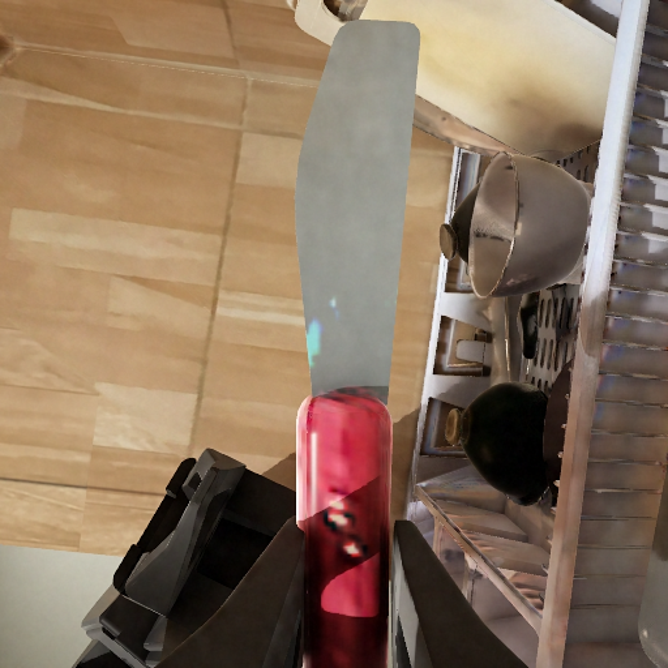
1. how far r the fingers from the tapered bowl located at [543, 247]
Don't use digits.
Thirty-seven centimetres
